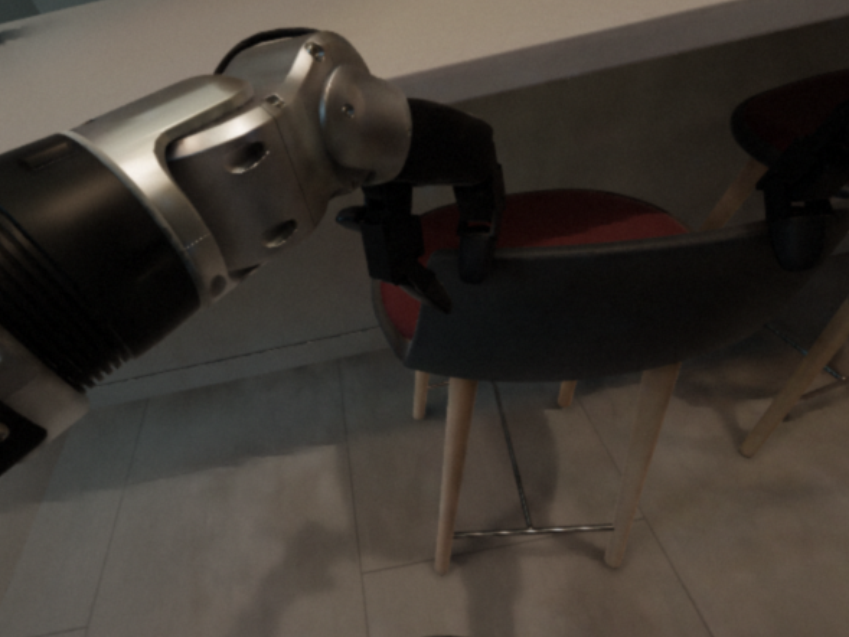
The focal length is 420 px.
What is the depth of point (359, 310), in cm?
115.7
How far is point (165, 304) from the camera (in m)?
0.110
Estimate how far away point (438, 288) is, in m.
0.254
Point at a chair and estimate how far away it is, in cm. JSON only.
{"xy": [558, 260], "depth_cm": 28.3}
